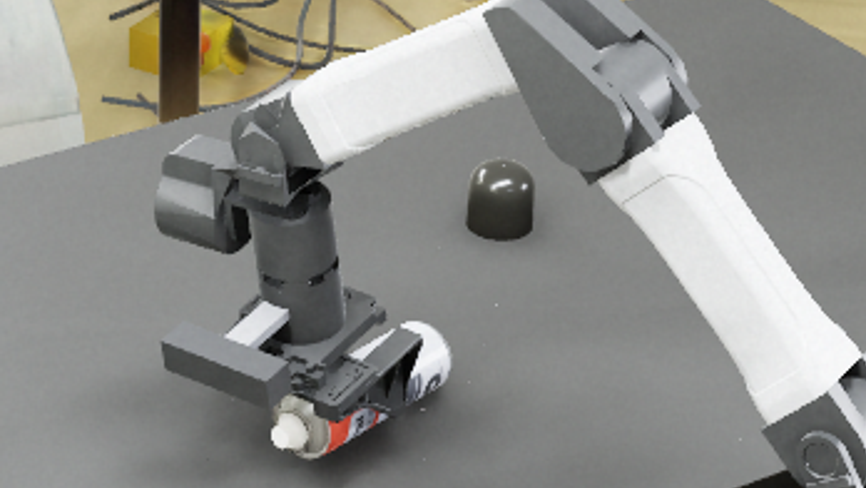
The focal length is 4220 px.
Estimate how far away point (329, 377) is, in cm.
290.7
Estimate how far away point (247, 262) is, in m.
3.23
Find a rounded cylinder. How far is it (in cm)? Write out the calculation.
Pixel: (511, 183)
Opposite edges: (497, 241), (504, 159)
Size in the image = √((504 − 497)² + (241 − 159)²) = 82 px
Real size ≈ 6.4 cm
Distance = focal length × real size / size in the image = 4220 × 6.4 / 82 = 329.4 cm
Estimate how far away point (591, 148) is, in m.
2.69
